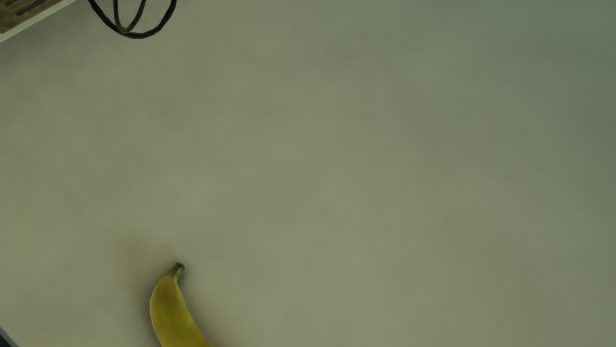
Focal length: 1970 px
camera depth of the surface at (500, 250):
6.5 ft.
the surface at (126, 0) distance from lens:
6.8 ft.
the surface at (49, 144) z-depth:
6.5 ft.
